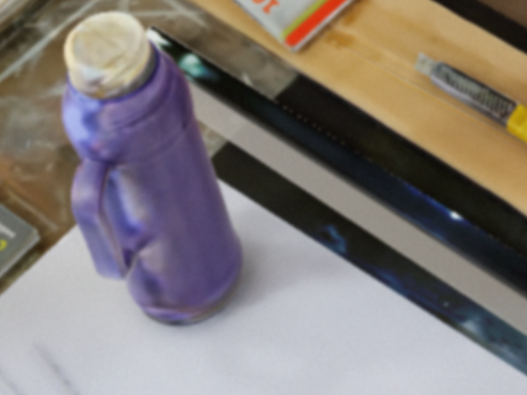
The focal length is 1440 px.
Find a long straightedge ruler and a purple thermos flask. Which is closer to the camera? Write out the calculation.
Long straightedge ruler: pixel (259, 128), depth ≈ 129.7 cm
Purple thermos flask: pixel (134, 169), depth ≈ 101.1 cm
Depths: 101.1 < 129.7
Answer: purple thermos flask
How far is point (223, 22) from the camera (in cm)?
138.7
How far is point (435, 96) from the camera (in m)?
1.310
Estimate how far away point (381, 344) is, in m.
1.145
